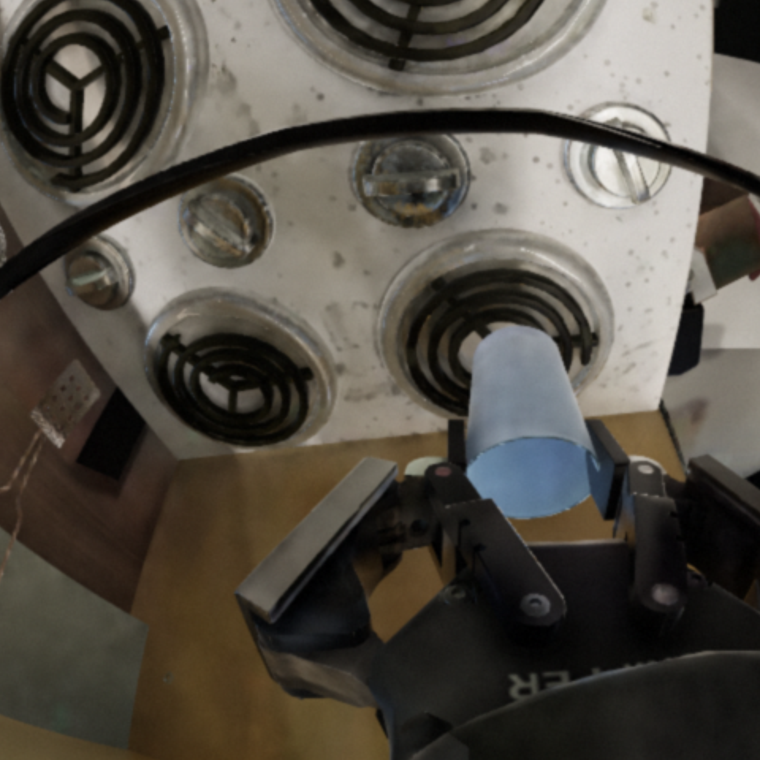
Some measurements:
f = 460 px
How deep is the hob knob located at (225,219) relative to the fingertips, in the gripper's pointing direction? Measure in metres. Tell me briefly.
The hob knob located at (225,219) is 0.052 m ahead.
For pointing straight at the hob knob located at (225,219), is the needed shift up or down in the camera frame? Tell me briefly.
I'd say up.
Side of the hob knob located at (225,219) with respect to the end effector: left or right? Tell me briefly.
Should be left.
